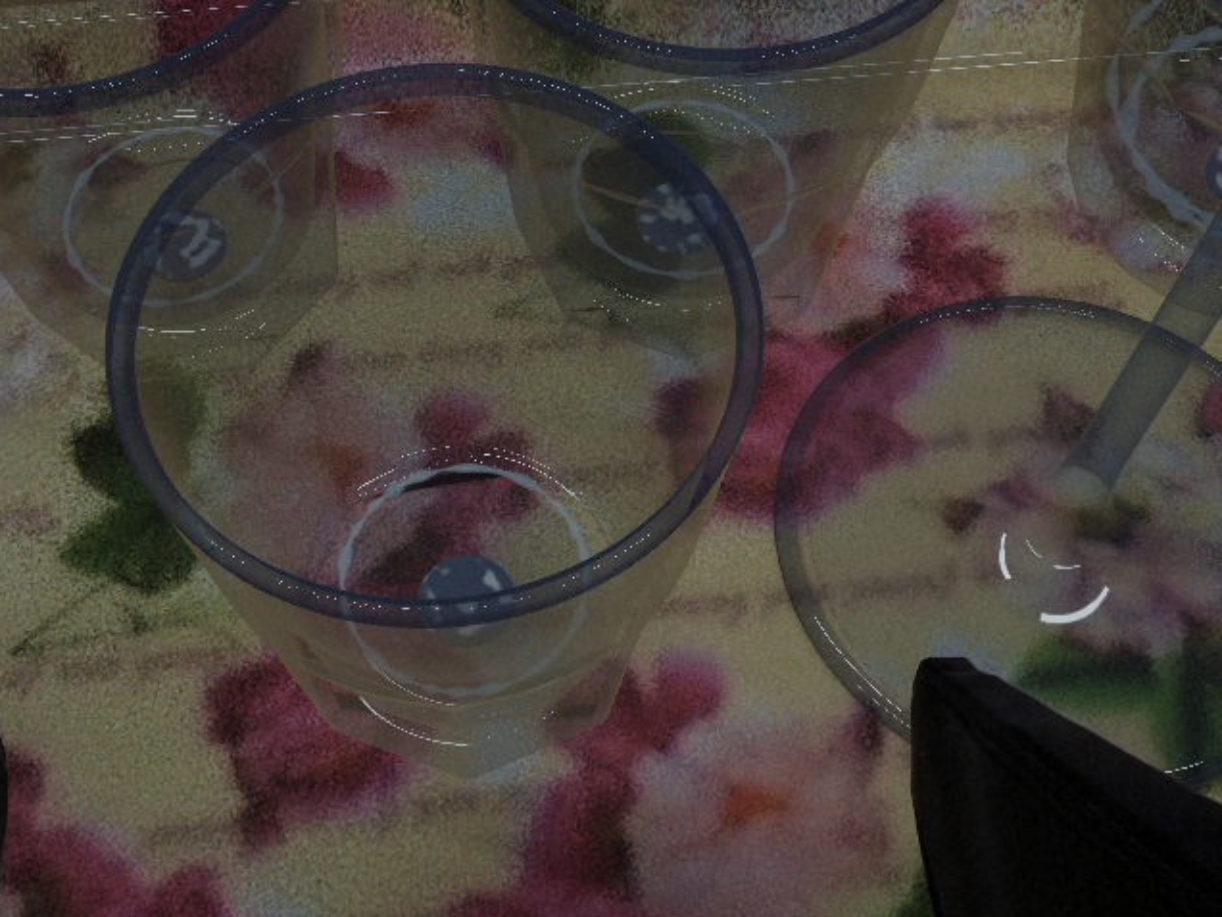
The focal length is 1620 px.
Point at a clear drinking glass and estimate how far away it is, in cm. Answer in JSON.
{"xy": [506, 272], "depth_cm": 19.3}
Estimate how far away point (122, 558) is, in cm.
22.4
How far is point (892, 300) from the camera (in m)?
0.240
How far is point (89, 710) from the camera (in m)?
0.214
